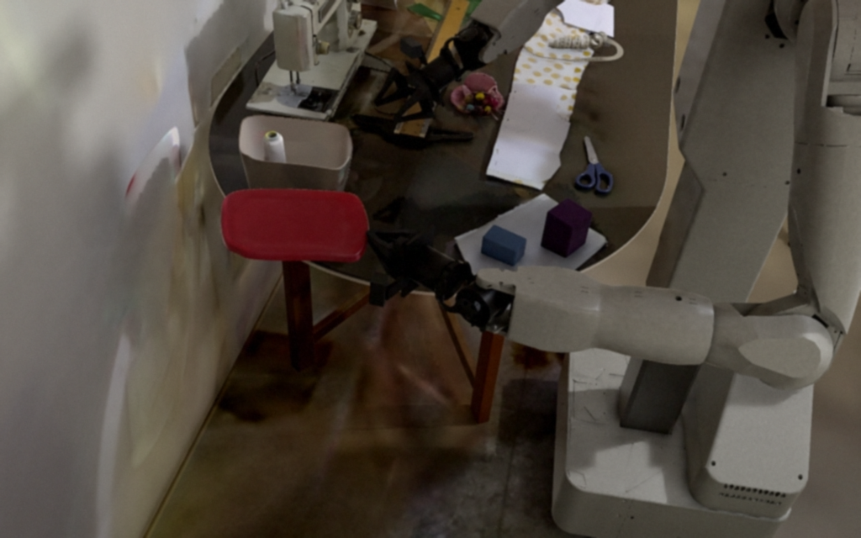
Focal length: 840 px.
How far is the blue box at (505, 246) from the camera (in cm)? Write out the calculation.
Actual size: about 8.4 cm
Edges: (482, 236), (523, 254)
Size in pixels = sqrt((523 - 482)^2 + (254 - 236)^2) = 45 px
Distance from the camera = focal length * actual size / size in pixels = 840 * 8.4 / 45 = 156.8 cm
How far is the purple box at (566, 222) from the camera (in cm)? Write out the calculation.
Actual size: about 10.2 cm
Edges: (559, 255), (572, 201)
Size in pixels = sqrt((572 - 559)^2 + (255 - 201)^2) = 56 px
Distance from the camera = focal length * actual size / size in pixels = 840 * 10.2 / 56 = 153.0 cm
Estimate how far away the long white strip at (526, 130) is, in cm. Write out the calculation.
Actual size: about 14.3 cm
Edges: (501, 123), (564, 142)
Size in pixels = sqrt((564 - 501)^2 + (142 - 123)^2) = 66 px
Distance from the camera = focal length * actual size / size in pixels = 840 * 14.3 / 66 = 182.0 cm
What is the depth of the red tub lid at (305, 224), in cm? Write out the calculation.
Actual size: about 22.8 cm
Edges: (220, 223), (368, 226)
Size in pixels = sqrt((368 - 220)^2 + (226 - 223)^2) = 148 px
Distance from the camera = focal length * actual size / size in pixels = 840 * 22.8 / 148 = 129.4 cm
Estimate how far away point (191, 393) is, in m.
2.093
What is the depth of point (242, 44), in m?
1.961
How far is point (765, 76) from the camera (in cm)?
128.8
